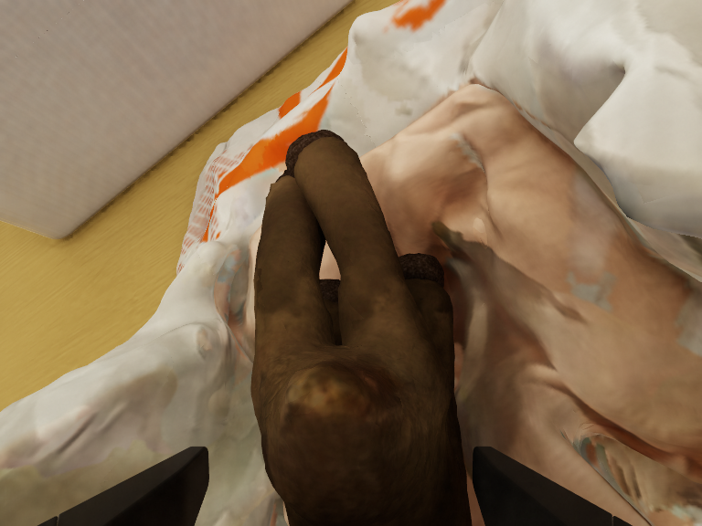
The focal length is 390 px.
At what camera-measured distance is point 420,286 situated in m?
0.147

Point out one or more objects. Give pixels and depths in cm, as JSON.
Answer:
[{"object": "brown stuffed toy", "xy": [362, 377], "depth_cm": 7.8}]

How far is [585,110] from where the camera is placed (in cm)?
8.1

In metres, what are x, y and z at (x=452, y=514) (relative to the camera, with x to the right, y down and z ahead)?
(0.025, 0.063, 0.097)

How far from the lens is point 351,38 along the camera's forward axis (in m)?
0.160

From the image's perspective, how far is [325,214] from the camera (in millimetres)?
127

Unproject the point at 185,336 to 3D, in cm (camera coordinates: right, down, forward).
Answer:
(-6.5, 2.9, 15.4)

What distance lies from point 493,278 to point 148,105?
0.880 ft

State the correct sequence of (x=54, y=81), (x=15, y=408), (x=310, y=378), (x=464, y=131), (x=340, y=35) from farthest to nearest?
(x=340, y=35)
(x=54, y=81)
(x=464, y=131)
(x=15, y=408)
(x=310, y=378)

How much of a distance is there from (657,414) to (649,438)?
0.011 meters

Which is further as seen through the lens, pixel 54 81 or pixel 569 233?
pixel 54 81

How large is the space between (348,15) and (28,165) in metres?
0.262

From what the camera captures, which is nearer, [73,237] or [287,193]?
[287,193]

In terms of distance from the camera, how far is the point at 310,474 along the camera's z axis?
0.238 feet

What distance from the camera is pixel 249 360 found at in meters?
0.187

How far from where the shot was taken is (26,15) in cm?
21.2

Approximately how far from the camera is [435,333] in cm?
14.1

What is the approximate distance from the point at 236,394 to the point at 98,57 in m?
0.229
